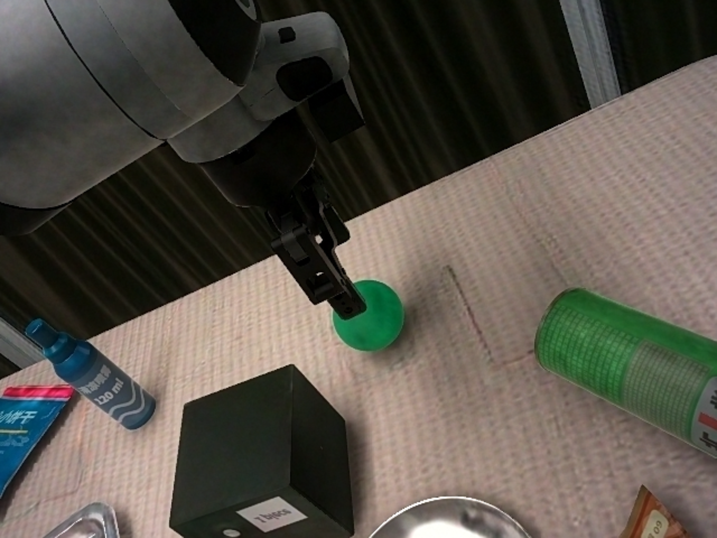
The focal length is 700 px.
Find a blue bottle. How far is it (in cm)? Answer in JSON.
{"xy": [131, 415], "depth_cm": 67.9}
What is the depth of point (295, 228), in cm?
44.9
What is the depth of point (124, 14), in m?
0.284
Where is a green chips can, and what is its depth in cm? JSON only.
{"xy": [568, 341], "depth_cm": 46.1}
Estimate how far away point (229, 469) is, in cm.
48.7
